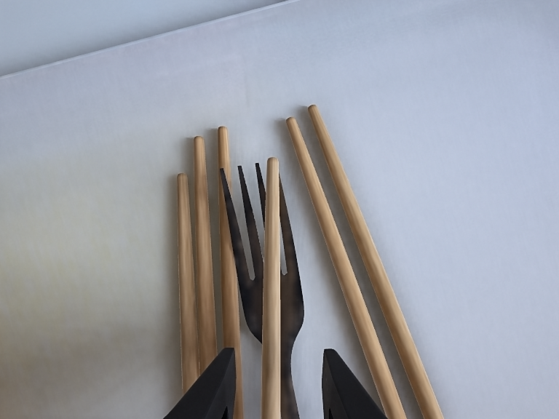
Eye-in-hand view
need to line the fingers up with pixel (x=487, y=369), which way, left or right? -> Right.
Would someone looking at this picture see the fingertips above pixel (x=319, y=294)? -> No.
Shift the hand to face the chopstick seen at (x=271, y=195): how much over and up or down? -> 0.3 cm to the left, 4.3 cm up.
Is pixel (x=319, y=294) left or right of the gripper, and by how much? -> 1.5 cm to the right.
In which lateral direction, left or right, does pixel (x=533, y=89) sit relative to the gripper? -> Right.
